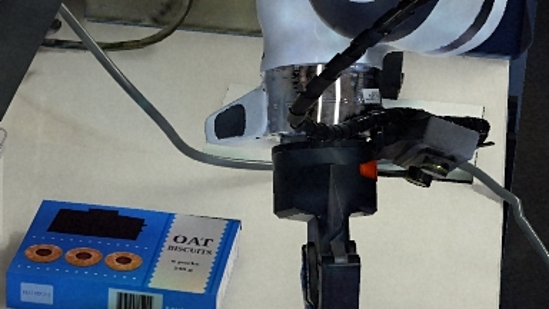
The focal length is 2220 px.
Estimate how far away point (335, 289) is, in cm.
152.2
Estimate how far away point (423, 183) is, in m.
1.613
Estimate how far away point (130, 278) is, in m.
2.061
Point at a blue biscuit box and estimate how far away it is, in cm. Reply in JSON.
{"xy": [152, 263], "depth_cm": 208.7}
